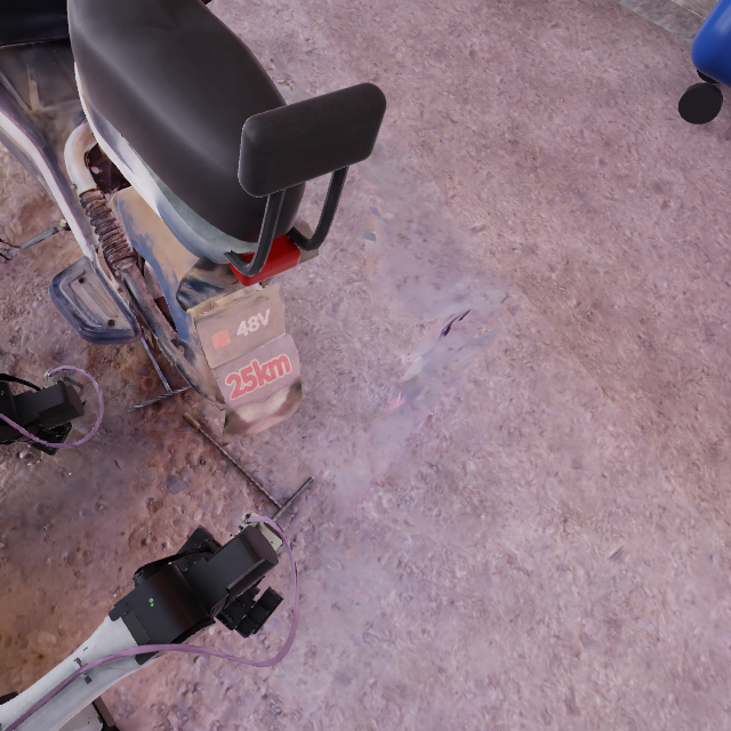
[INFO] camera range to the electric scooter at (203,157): 0.75 m
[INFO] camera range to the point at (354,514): 1.35 m
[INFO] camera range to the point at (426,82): 2.05 m
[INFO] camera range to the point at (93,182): 1.14 m
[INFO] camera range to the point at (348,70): 2.00 m
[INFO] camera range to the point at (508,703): 1.25 m
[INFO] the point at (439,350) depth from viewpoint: 1.59 m
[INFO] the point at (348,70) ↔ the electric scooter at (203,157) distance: 1.41 m
